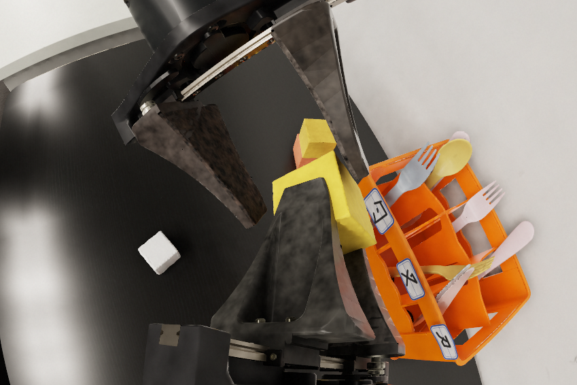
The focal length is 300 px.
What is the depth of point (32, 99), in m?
0.412
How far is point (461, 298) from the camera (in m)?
0.259
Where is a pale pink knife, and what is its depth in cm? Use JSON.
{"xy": [522, 230], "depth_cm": 22.1}
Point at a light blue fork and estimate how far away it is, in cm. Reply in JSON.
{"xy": [416, 170], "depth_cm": 27.3}
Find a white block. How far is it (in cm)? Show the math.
Position in the image: (158, 252)
Endpoints: (147, 263), (171, 243)
Span in pixels = sqrt((171 - 147)**2 + (263 - 243)**2) = 31 px
Physical span ~ 3.4 cm
Distance = focal length * physical span / span in pixels = 300 * 3.4 / 31 = 32.9 cm
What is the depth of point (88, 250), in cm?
33.3
